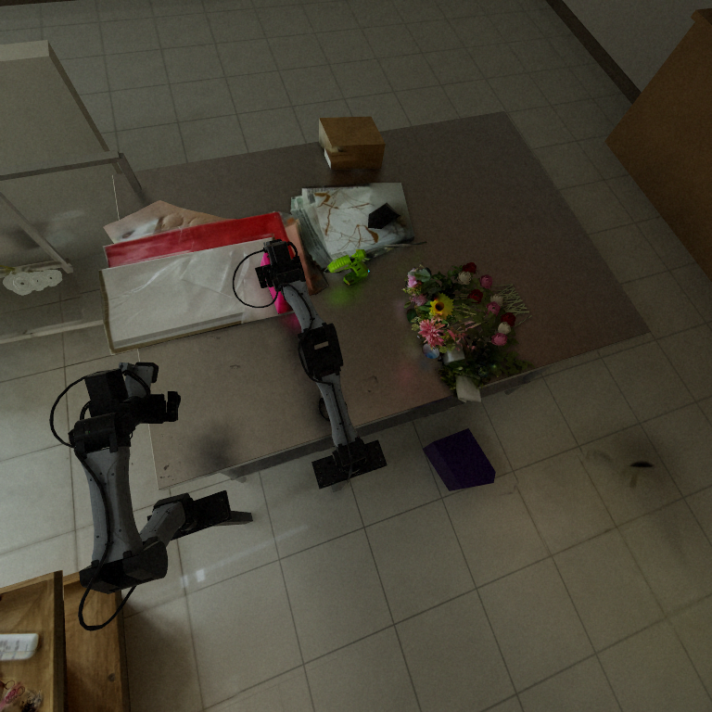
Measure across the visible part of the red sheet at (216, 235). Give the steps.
Physical size ≈ 62.4 cm
Endpoints: (104, 252), (284, 226)
Size in pixels = √((284 − 104)² + (252 − 226)²) = 182 px
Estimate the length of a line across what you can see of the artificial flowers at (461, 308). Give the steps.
Physical size ≈ 40.9 cm
Endpoints: (439, 271), (501, 373)
Size in pixels = √((501 − 439)² + (373 − 271)²) = 119 px
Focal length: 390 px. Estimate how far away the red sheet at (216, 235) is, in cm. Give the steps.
Depth = focal length × physical size / size in pixels = 390 × 62.4 / 182 = 133.7 cm
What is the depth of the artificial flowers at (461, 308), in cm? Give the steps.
Depth = focal length × physical size / size in pixels = 390 × 40.9 / 119 = 134.0 cm
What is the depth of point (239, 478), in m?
1.87
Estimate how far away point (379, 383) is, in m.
1.28
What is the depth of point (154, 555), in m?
0.69
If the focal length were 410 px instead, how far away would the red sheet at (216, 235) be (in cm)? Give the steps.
Depth = focal length × physical size / size in pixels = 410 × 62.4 / 182 = 140.6 cm
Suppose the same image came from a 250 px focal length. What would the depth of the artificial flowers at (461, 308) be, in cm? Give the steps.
Depth = focal length × physical size / size in pixels = 250 × 40.9 / 119 = 85.9 cm
